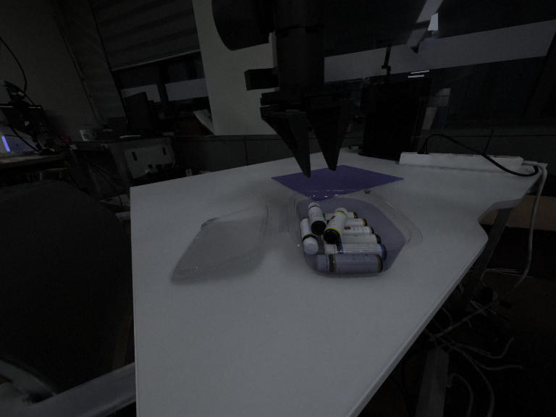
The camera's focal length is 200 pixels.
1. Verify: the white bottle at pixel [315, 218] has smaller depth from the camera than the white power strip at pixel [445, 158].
Yep.
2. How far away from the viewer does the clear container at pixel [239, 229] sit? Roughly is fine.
0.31 m.
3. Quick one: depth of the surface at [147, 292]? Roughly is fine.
0.25 m.
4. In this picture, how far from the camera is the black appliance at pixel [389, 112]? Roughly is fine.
0.83 m.
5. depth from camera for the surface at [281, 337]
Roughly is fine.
0.19 m.
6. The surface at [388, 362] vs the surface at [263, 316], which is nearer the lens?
The surface at [388, 362].
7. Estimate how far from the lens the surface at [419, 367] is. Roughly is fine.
0.79 m.
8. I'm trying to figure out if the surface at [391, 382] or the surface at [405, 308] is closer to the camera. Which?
The surface at [405, 308].
